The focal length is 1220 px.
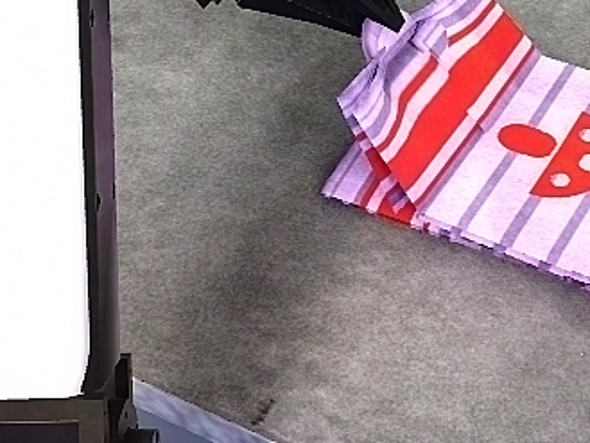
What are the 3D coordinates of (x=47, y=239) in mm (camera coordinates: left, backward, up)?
(78, -393, -5)

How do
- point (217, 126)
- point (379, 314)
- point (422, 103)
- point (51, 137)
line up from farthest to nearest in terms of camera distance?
point (217, 126)
point (422, 103)
point (379, 314)
point (51, 137)

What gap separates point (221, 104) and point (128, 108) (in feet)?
0.186

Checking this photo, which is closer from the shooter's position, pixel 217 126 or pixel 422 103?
pixel 422 103

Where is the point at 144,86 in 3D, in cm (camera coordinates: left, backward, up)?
(9.3, -76.1, 8.4)

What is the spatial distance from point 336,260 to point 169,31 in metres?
0.227

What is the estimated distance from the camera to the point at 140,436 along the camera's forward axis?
0.430 meters

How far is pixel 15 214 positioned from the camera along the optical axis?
392mm

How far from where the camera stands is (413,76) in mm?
682

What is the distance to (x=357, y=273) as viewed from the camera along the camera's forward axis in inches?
25.65

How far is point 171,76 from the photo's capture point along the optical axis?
76.7cm

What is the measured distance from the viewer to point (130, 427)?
0.440 metres

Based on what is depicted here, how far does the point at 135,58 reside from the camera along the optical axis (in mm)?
781

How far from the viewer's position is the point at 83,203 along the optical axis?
1.303 ft

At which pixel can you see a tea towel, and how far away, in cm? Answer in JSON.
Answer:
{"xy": [524, 174], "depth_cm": 67.2}

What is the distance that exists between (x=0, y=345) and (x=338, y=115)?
37.4 centimetres

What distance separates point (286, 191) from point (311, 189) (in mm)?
14

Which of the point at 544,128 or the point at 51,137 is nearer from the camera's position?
the point at 51,137
